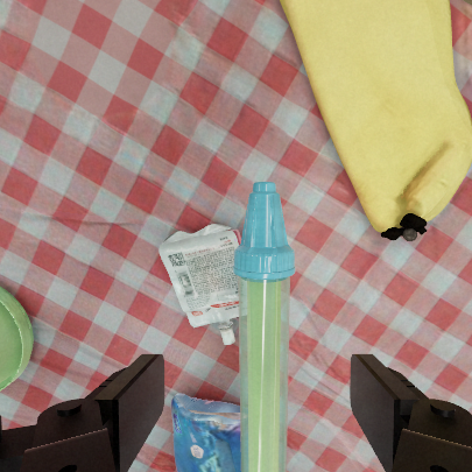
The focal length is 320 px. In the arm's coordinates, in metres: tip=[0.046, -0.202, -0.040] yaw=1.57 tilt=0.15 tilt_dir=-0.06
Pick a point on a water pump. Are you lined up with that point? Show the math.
Water pump: at (262, 467)
Spot straight below the gripper: (258, 335)
Gap right in the picture ≈ 0.002 m
Gap up in the picture ≈ -0.076 m
Picture right, in the arm's axes = (cos(yaw), sin(yaw)) = (cos(1.57), sin(1.57)) = (0.001, 1.000)
Picture up, in the arm's axes = (-sin(yaw), cos(yaw)) = (-1.000, 0.001)
Move = gap right * picture right + gap up * picture up = 0.002 * (0.001, 1.000) + (-0.076) * (-1.000, 0.001) = (0.076, 0.002) m
Target = tip + move = (0.046, -0.202) + (0.076, 0.002) = (0.122, -0.200) m
Length of the move = sqrt(0.076^2 + 0.002^2) = 0.076 m
Lined up (within 0.02 m)? 0.076 >= 0.02, so no
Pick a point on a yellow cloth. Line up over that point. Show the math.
Yellow cloth: at (401, 136)
Spot straight below the gripper: (258, 335)
Gap right in the picture ≈ 0.140 m
Gap up in the picture ≈ 0.123 m
Picture right, in the arm's axes = (cos(yaw), sin(yaw)) = (cos(1.57), sin(1.57)) = (0.001, 1.000)
Picture up, in the arm's axes = (-sin(yaw), cos(yaw)) = (-1.000, 0.001)
Move = gap right * picture right + gap up * picture up = 0.140 * (0.001, 1.000) + 0.123 * (-1.000, 0.001) = (-0.123, 0.140) m
Target = tip + move = (0.046, -0.202) + (-0.123, 0.140) = (-0.077, -0.062) m
Length of the move = sqrt((-0.123)^2 + 0.140^2) = 0.186 m
Lined up already (within 0.02 m)? 0.186 >= 0.02, so no
